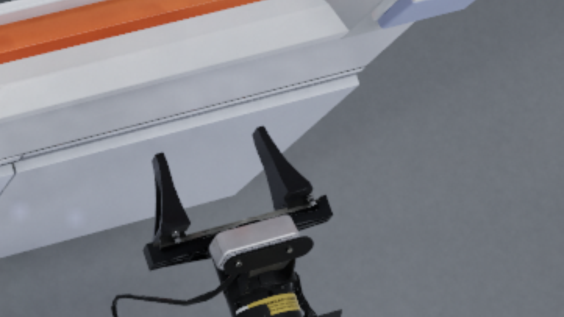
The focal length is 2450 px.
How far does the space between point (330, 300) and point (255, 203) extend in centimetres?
15.5

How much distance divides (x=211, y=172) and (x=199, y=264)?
12.73 inches

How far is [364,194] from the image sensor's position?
314.6 centimetres

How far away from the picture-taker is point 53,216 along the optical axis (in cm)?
270.9

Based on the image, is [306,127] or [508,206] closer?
[306,127]

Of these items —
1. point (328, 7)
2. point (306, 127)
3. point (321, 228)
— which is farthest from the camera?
point (321, 228)

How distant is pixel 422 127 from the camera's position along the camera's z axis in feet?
10.471

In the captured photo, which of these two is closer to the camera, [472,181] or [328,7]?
[328,7]

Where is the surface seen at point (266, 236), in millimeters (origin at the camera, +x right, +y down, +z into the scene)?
(-13, 63, 1984)

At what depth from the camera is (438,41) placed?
3228 millimetres

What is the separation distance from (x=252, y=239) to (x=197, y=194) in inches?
35.59

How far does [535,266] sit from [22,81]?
1200 mm

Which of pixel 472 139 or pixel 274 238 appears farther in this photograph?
pixel 472 139

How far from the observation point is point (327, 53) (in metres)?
2.367

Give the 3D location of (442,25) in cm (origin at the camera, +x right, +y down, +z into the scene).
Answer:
(21.2, -17.5, 323.6)

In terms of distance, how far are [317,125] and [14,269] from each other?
0.444m

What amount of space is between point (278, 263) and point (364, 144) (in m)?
1.159

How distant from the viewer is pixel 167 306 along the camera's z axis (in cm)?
303.6

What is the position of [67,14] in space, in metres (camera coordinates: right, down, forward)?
(-0.179, -0.120, 2.038)

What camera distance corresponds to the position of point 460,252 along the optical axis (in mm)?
3163

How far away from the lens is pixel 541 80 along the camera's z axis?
10.683ft

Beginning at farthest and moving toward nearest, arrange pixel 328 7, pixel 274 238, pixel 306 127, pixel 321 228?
pixel 321 228, pixel 306 127, pixel 328 7, pixel 274 238

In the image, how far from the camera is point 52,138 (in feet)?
7.678
